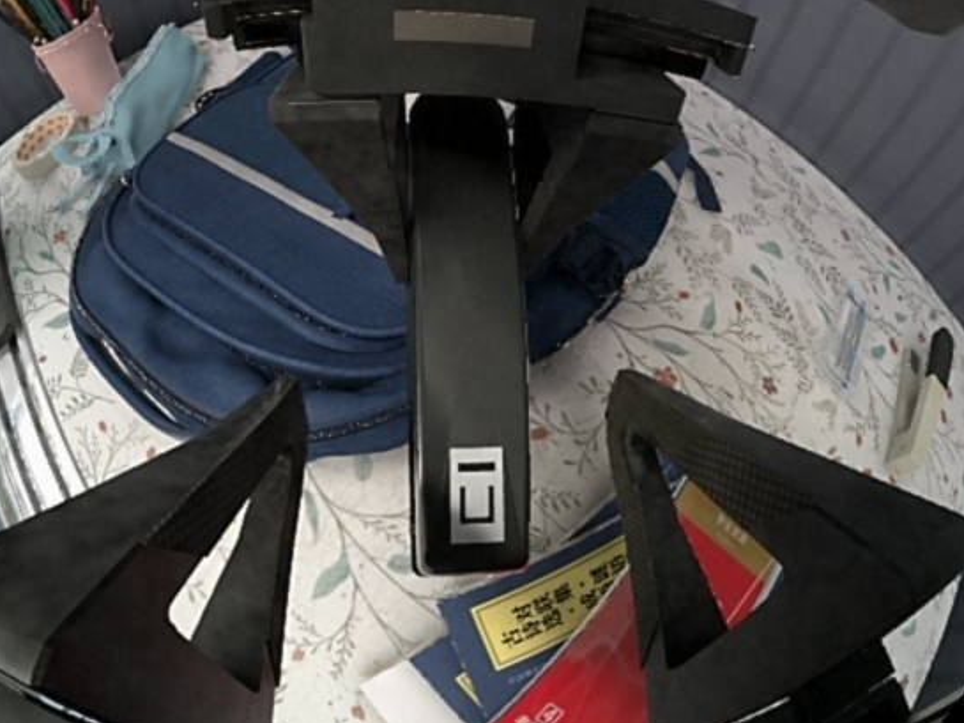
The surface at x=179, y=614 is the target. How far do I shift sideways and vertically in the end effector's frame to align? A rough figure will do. Left: 14cm and down: 17cm.
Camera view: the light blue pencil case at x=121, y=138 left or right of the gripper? Left.
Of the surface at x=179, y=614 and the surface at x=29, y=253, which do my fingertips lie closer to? The surface at x=179, y=614.
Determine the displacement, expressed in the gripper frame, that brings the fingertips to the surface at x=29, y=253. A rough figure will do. Left: 36cm, down: 5cm and forward: 22cm.
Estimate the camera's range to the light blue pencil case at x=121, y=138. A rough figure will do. Around 32cm.
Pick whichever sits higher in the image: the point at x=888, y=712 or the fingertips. The fingertips.
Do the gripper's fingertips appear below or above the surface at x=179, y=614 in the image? Above.
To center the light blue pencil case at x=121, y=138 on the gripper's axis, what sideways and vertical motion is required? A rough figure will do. Left: 26cm and up: 3cm.
